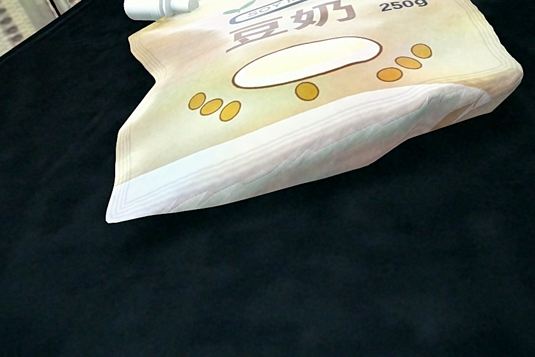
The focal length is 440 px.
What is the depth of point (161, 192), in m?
0.118
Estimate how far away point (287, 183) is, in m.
0.119
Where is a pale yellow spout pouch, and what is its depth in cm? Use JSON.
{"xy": [300, 82], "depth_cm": 12.6}
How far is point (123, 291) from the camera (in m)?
0.113
